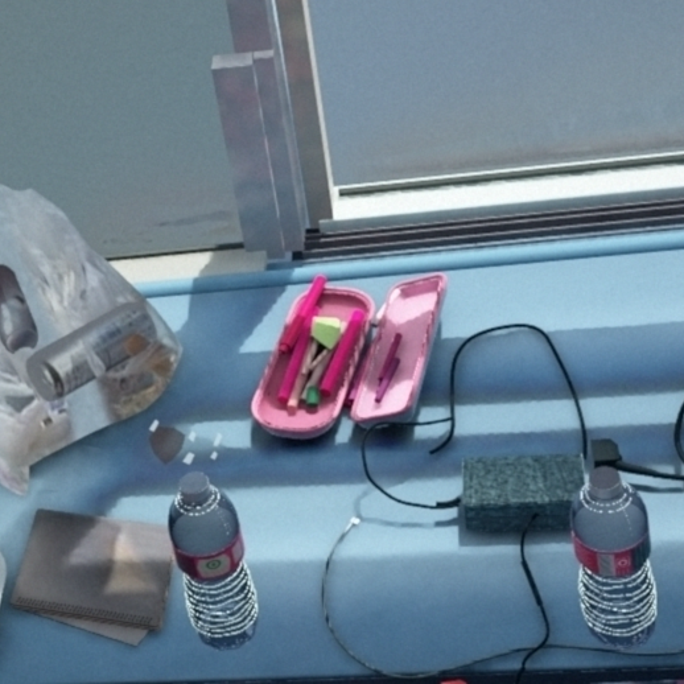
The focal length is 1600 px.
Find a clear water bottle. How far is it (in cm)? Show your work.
Position in the image: (227, 625)
Edge pixels: (183, 576), (244, 561)
Size in the image = sqrt((244 - 183)^2 + (576 - 561)^2) = 63 px
True size ≈ 5.7 cm
Depth = focal length * true size / size in the image = 1600 * 5.7 / 63 = 144.8 cm
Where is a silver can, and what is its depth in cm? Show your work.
Position in the image: (107, 337)
Edge pixels: (32, 384), (151, 317)
Size in the image = sqrt((151 - 32)^2 + (384 - 317)^2) = 137 px
True size ≈ 15.2 cm
Depth = focal length * true size / size in the image = 1600 * 15.2 / 137 = 177.5 cm
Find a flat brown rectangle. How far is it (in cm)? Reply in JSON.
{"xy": [130, 563], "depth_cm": 162.2}
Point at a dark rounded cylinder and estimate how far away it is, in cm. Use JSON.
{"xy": [9, 300], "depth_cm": 181.2}
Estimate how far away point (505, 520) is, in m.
1.568
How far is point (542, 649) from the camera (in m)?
1.458
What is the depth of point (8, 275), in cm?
185.2
